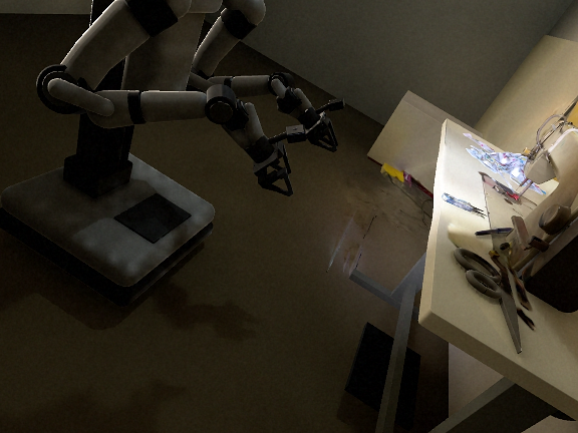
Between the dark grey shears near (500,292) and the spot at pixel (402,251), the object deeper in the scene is the spot at pixel (402,251).
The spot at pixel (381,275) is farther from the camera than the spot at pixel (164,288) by 1.8 ft.
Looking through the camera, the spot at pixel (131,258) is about 3.7 ft away.
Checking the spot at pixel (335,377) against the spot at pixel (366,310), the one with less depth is the spot at pixel (335,377).
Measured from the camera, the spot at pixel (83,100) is 2.3 ft away.
